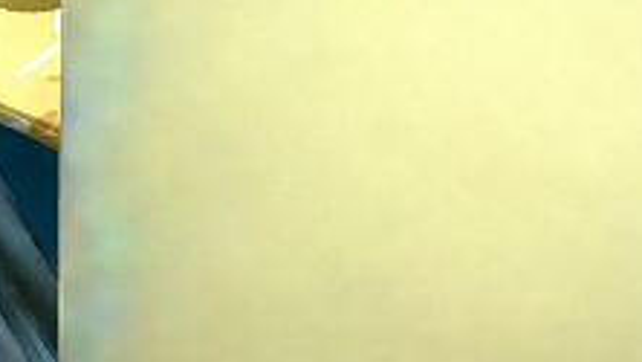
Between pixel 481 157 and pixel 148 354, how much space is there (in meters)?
0.04

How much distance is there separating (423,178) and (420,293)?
11mm

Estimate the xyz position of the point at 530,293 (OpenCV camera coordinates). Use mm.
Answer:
(20, 11, 149)

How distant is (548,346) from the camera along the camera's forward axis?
15.0cm

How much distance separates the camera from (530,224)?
0.15m

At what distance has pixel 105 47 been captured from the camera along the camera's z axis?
148 millimetres

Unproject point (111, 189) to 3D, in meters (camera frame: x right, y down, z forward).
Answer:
(-0.020, 0.001, 0.151)

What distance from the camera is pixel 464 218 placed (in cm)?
14.8

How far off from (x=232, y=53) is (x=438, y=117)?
20 millimetres

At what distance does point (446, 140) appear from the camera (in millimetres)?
146

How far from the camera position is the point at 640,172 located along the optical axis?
0.476 ft

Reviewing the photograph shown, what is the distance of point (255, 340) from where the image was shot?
0.501ft

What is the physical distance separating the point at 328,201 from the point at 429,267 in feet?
0.04

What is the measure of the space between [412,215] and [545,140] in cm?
1.4

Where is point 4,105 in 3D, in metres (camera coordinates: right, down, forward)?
(-0.034, -0.008, 0.176)

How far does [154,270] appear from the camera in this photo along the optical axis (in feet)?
0.50

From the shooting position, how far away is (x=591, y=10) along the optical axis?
142 mm
